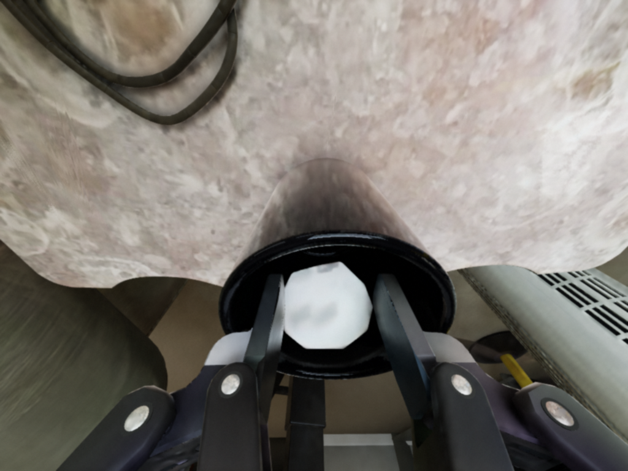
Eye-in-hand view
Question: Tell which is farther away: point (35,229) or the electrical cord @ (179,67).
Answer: Point (35,229)

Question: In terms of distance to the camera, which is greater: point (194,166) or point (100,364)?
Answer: Point (100,364)

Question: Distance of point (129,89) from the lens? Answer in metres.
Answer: About 0.112 meters

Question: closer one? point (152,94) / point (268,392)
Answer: Point (268,392)

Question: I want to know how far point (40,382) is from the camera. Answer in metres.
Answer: About 0.198 meters

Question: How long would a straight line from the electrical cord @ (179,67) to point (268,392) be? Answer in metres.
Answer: About 0.150 meters

